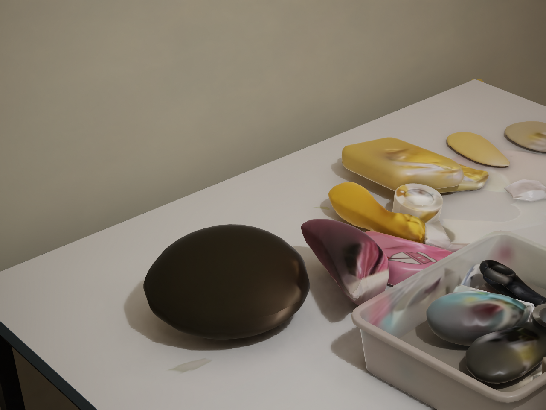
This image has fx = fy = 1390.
- Please determine how far apart the dark pink wedge @ <358, 250> and the dark glossy ovoid @ <500, 358> are. (Unit: cm) Just the number.
= 30
- What is the direct line distance between the surface at <220, 336> and the dark brown ovoid @ <239, 299> in cm? Just the number.
= 7
- what depth is the dark pink wedge @ <358, 250> at
(Unit: cm) Just the number.
= 201
